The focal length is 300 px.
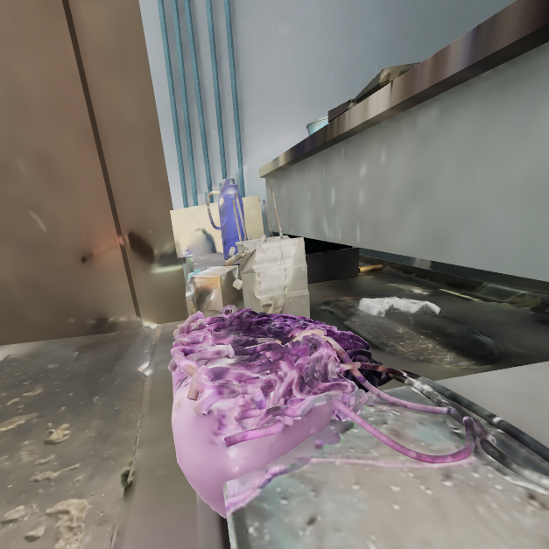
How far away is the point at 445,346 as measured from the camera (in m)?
0.653

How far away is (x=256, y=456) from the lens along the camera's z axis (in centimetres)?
20.0

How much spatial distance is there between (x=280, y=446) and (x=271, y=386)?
0.175 ft

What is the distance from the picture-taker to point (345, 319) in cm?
83.3

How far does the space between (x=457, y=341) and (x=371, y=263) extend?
2.784 ft

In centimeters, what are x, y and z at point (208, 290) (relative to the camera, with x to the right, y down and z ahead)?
(-21.8, 5.5, 96.0)

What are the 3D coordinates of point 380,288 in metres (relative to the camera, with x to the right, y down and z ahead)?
(0.350, 0.061, 1.101)

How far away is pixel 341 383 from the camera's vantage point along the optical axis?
217 millimetres

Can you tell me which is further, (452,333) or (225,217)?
(225,217)

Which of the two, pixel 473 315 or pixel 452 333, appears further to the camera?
pixel 473 315

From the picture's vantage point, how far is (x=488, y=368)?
564 mm

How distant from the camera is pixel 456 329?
2.403ft

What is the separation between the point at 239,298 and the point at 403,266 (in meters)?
0.672

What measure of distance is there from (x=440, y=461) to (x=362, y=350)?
0.125m

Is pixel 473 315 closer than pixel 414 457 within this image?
No

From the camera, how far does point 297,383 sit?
21.7cm

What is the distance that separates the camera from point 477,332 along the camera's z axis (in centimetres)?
71.4
